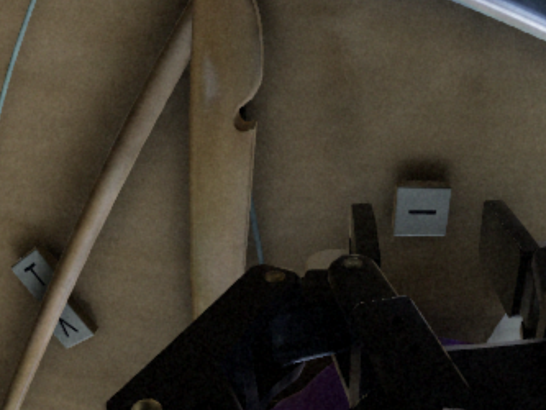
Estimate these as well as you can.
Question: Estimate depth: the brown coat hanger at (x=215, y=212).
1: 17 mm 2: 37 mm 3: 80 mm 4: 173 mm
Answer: 4: 173 mm

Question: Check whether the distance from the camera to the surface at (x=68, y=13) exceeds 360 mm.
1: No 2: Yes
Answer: 1: No

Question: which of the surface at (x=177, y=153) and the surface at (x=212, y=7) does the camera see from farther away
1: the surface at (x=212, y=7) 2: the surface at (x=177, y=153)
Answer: 2: the surface at (x=177, y=153)

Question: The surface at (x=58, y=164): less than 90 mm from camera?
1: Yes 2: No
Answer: 2: No

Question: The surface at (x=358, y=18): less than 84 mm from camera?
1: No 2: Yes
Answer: 1: No

